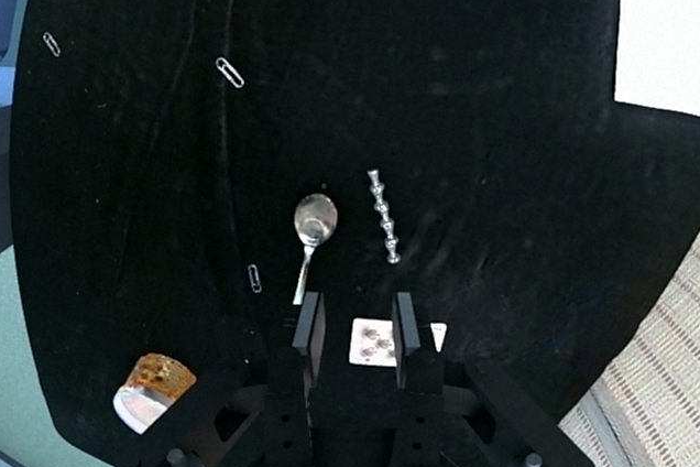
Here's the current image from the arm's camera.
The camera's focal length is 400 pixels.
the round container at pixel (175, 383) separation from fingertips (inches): 12
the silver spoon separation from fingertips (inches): 6
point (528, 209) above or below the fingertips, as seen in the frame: above
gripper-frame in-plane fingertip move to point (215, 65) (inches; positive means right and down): -4, -4
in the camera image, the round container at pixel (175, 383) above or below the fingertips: below
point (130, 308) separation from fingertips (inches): 12
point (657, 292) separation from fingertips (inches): 14
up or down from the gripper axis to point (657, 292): down
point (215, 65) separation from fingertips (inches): 8
